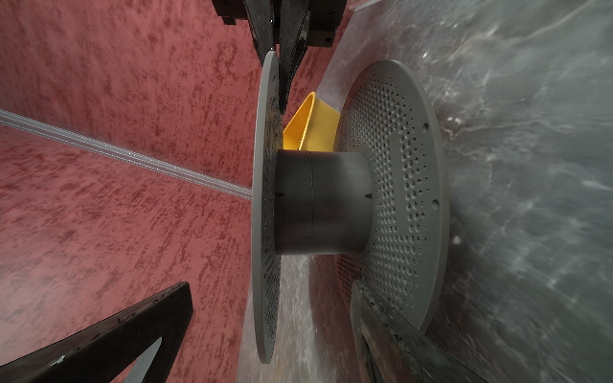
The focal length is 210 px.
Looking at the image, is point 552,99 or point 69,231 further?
point 69,231

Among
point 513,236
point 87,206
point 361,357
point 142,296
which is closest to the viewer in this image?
point 361,357

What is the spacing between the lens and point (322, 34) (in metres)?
0.179

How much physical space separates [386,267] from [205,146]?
82.9 centimetres

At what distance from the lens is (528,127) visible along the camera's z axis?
0.374ft

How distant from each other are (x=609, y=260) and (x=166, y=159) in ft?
3.269

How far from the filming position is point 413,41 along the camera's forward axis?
0.244 m

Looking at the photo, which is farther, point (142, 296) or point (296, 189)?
point (142, 296)

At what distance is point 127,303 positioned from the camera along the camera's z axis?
1.517ft

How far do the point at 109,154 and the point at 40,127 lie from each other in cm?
18.9

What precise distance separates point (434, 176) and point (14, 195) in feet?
2.935

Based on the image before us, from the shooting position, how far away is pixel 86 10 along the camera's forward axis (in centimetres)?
53.6

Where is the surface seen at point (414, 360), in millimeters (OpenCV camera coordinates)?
(20, 31, 38)

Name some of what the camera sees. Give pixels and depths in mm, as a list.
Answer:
- grey round spool (386, 207): 112 mm

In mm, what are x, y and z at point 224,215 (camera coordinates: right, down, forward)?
(-310, 92, 782)

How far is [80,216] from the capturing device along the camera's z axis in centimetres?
55.0

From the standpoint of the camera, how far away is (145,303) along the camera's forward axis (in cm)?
6.1

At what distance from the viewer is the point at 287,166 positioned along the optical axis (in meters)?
0.133
